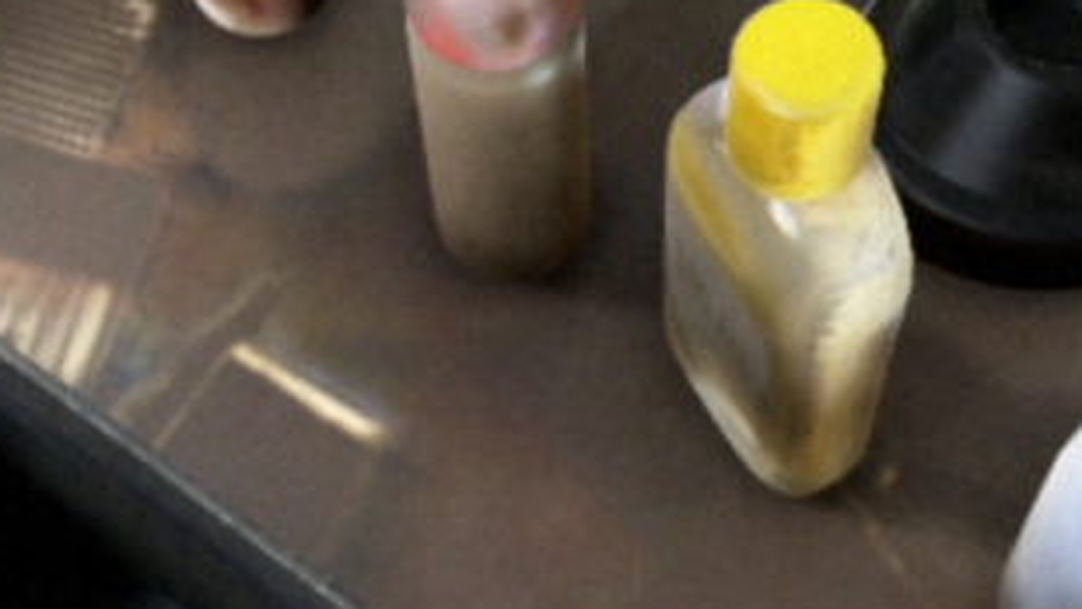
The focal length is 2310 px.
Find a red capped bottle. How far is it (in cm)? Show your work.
Pixel: (519, 141)
Edge pixels: (427, 153), (587, 133)
Apparent size = √((587 - 427)² + (153 - 133)²) = 161 px
Real size ≈ 3.1 cm
Depth = focal length · real size / apparent size = 2310 · 3.1 / 161 = 44.5 cm
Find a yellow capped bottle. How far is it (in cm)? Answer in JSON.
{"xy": [758, 271], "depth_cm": 38.2}
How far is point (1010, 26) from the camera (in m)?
0.466
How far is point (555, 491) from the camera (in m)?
0.462
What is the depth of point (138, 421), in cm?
47.1
